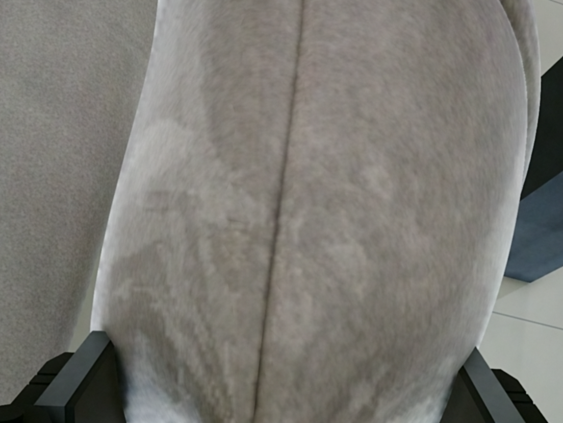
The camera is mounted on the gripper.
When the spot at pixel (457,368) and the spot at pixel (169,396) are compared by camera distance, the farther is the spot at pixel (457,368).
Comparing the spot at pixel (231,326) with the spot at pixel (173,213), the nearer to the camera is the spot at pixel (231,326).
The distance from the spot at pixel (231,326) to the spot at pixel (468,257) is 5.1cm.
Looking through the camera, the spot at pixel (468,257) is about 11.7cm away.
